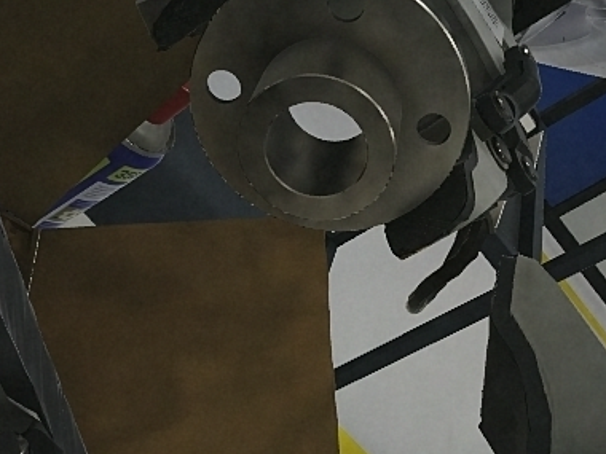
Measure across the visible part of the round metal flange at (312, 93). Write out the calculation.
Physical span ~ 5.5 cm
Edges: (188, 93), (470, 93)
Span in the image = 470 - 188 = 282 px
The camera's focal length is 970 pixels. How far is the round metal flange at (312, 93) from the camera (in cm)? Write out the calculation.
Distance = focal length * physical span / span in the image = 970 * 5.5 / 282 = 18.9 cm
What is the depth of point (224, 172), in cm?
19.7
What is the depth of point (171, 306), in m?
0.38
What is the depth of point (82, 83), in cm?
37.4
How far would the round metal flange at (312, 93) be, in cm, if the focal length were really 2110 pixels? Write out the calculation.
Distance = focal length * physical span / span in the image = 2110 * 5.5 / 282 = 41.2 cm
